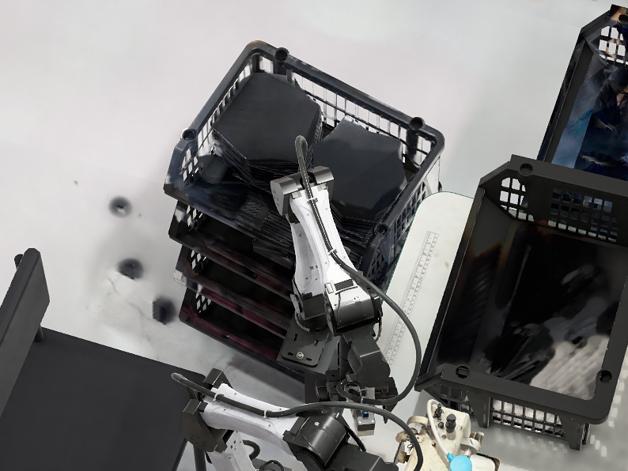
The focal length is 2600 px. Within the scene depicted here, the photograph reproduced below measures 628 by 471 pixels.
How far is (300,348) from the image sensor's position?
4723 millimetres

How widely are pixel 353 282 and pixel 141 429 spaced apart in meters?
0.823

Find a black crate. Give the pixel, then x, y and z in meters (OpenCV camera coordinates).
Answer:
(505, 329), at (0.350, 0.171, 4.735)

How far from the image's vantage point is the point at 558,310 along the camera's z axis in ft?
15.591

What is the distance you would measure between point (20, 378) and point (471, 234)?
0.947 m

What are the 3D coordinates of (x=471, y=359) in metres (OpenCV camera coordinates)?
(0.285, 0.225, 4.715)

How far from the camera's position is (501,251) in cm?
482.2

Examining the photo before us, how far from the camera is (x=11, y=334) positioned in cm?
473.8

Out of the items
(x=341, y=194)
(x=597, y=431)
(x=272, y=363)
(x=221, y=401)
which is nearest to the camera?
(x=221, y=401)

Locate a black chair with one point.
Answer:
[118, 437]

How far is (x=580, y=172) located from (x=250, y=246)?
85.5 cm

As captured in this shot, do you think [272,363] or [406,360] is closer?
[406,360]

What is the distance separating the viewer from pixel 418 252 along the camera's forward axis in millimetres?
4839

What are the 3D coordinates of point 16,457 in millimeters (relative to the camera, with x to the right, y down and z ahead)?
(-569, 424, 4959)

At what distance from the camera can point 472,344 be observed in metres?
4.726

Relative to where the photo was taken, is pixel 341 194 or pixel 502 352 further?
pixel 341 194

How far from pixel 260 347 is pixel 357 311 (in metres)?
1.262

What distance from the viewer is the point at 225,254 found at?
5232mm

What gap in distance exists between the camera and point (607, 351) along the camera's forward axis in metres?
4.524
